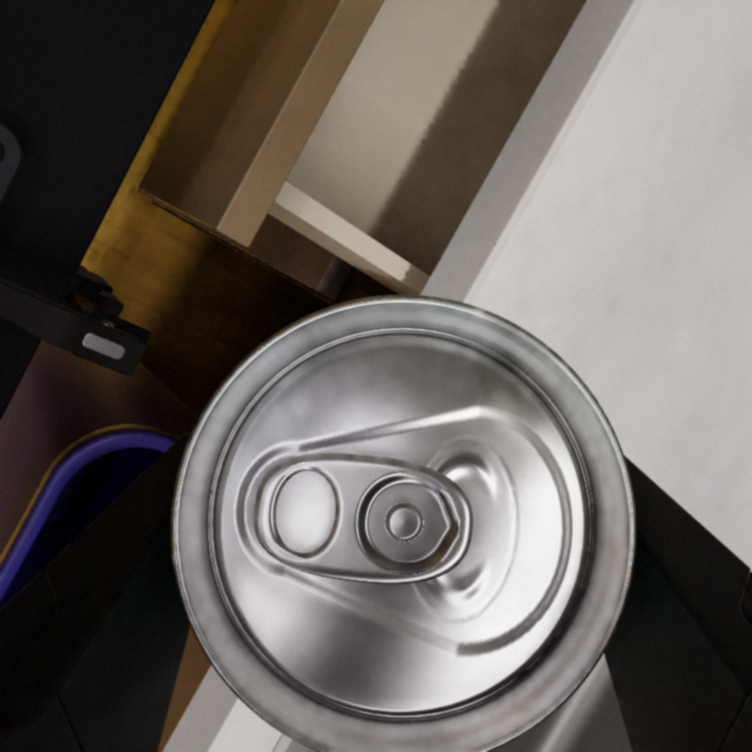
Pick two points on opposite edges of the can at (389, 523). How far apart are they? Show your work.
Physical span ≈ 5.4 cm
Edge pixels: (171, 523), (636, 523)
Span in the image = 636 − 171 = 465 px
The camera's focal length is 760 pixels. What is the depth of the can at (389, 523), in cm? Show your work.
Depth = focal length × physical span / span in the image = 760 × 5.4 / 465 = 8.8 cm
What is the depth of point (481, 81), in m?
0.540
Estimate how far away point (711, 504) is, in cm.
56.5
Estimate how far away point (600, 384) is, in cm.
46.0
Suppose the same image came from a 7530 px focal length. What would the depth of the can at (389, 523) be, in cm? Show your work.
Depth = focal length × physical span / span in the image = 7530 × 5.4 / 465 = 87.4 cm
